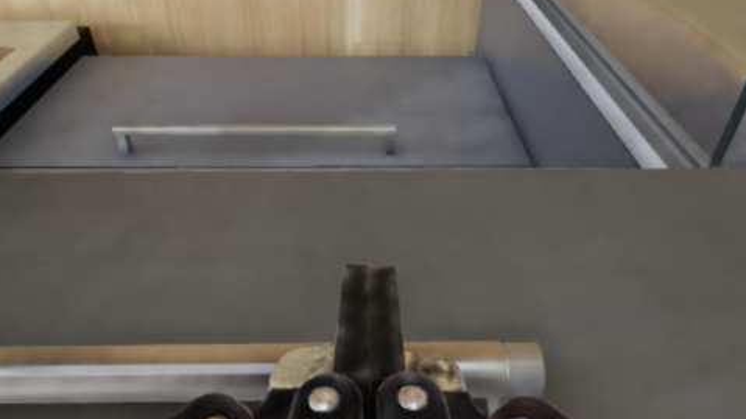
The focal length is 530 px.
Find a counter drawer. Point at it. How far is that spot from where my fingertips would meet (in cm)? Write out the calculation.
Where the fingertips would meet: pixel (364, 298), depth ≈ 13.8 cm
Counter drawer: pixel (239, 105), depth ≈ 75.4 cm
Forward = object depth − fingertip depth = 75.4 − 13.8 = 61.6 cm
Right of the fingertips ≈ -17.3 cm
Down from the fingertips ≈ -11.0 cm
Total distance = √(forward² + right² + down²) = √(61.6² + (-17.3)² + (-11.0)²) = 64.9 cm
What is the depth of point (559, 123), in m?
0.566
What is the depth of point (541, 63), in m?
0.622
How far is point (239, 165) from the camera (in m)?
0.635
